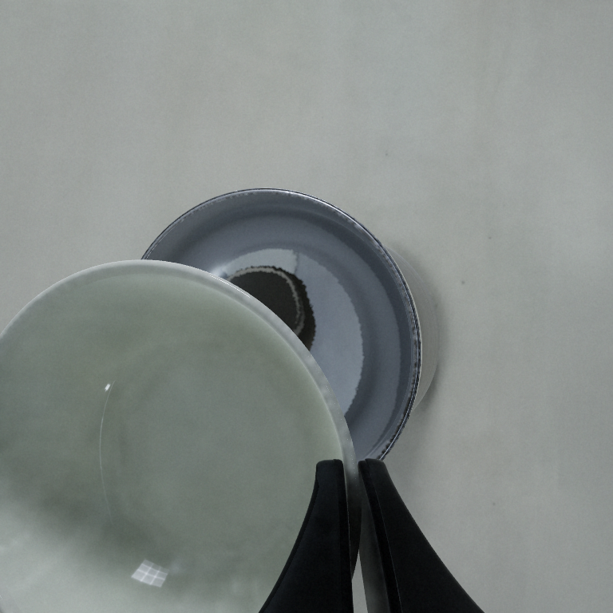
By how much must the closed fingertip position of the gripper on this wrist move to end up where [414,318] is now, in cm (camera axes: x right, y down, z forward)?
(3.1, -4.3, 6.4)

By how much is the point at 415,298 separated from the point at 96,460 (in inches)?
7.17

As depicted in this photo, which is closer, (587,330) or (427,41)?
(587,330)

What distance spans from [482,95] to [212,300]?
247mm

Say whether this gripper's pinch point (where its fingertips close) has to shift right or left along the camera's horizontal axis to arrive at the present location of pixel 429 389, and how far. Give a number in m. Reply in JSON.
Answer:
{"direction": "right", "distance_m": 0.066}

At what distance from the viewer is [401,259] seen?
32.1cm

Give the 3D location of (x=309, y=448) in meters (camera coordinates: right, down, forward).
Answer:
(0.001, 0.049, 0.179)

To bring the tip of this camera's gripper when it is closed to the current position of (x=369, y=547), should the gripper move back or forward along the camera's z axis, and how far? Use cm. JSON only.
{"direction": "back", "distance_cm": 1.9}

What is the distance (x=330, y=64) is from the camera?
13.92 inches

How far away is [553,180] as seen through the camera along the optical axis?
313 mm

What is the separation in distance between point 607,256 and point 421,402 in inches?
5.43

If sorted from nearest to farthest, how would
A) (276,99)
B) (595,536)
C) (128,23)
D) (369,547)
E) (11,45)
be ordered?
1. (369,547)
2. (595,536)
3. (276,99)
4. (128,23)
5. (11,45)

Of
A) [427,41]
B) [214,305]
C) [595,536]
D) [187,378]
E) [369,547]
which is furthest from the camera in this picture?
[427,41]

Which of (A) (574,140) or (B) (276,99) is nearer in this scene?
(A) (574,140)

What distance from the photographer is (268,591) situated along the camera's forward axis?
17.0cm

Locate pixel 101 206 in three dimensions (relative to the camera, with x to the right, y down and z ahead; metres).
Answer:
(-0.157, -0.077, 0.403)

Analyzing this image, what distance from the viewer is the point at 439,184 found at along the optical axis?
33.2 centimetres

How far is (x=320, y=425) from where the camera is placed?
173mm

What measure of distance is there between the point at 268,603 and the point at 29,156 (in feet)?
1.418

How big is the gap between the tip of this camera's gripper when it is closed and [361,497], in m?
0.010

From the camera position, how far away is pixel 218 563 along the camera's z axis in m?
0.187

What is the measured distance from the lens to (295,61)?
361 mm

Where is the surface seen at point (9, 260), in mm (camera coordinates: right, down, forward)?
(-242, -37, 428)

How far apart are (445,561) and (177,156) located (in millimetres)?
329

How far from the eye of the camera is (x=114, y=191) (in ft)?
1.314

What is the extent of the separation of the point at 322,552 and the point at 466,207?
0.267 meters

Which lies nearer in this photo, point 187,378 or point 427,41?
point 187,378
